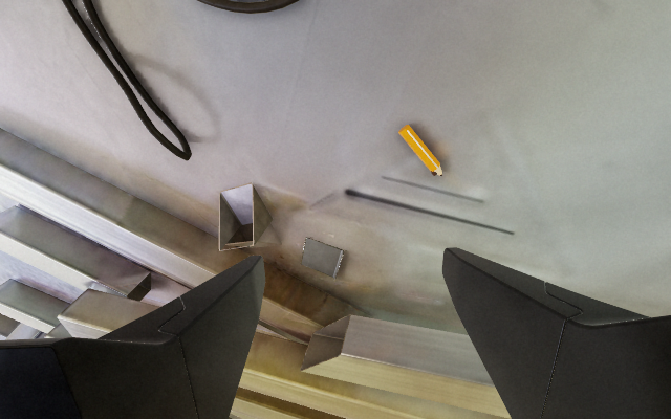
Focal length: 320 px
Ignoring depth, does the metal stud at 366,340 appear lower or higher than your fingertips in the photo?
Lower
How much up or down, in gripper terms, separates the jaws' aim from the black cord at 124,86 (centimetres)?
Up: 6.4cm
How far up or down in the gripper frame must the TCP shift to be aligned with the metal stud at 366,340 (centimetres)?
Down: 16.2cm
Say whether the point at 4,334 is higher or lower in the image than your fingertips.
Lower
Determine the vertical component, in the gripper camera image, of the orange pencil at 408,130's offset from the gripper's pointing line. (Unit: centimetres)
Up: 3.1cm
